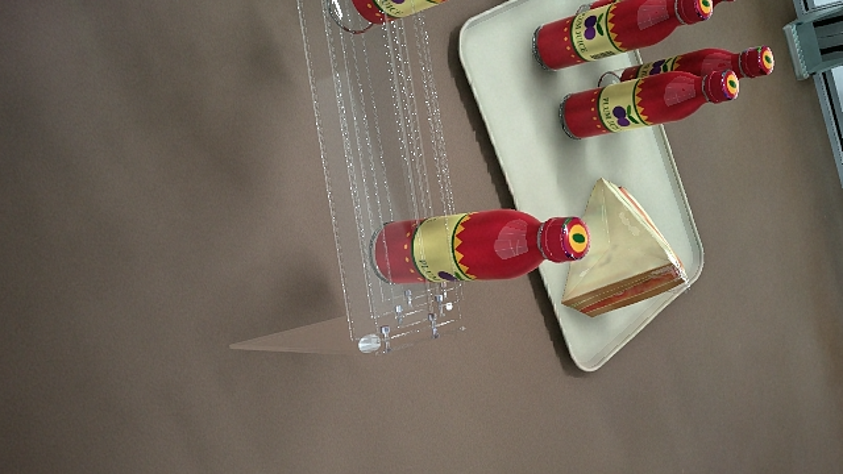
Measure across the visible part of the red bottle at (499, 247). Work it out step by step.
True size ~ 4.7 cm
Edge pixels: (495, 209), (503, 279)
Apparent size = sqrt((503 - 495)**2 + (279 - 209)**2) = 70 px
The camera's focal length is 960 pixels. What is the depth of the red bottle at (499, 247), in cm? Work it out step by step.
Depth = focal length * true size / apparent size = 960 * 4.7 / 70 = 64.5 cm
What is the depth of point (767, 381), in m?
1.233
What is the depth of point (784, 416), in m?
1.255
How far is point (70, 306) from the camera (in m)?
0.662
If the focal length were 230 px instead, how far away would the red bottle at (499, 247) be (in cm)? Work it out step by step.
Depth = focal length * true size / apparent size = 230 * 4.7 / 70 = 15.4 cm
